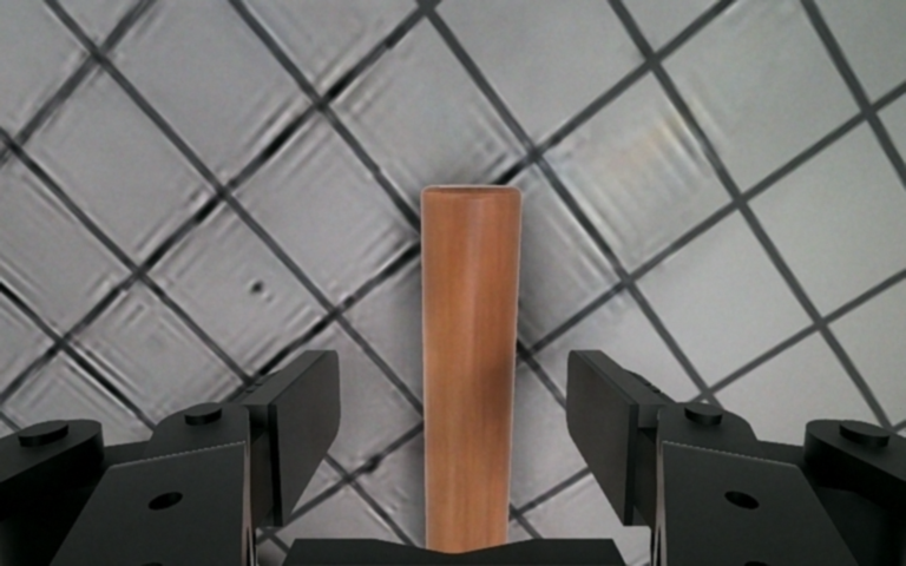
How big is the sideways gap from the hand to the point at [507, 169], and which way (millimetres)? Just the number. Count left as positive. -16
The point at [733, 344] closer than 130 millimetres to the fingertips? yes
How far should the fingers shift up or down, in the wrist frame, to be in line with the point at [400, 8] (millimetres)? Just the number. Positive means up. 97
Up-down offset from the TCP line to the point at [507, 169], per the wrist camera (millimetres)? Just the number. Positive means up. 57
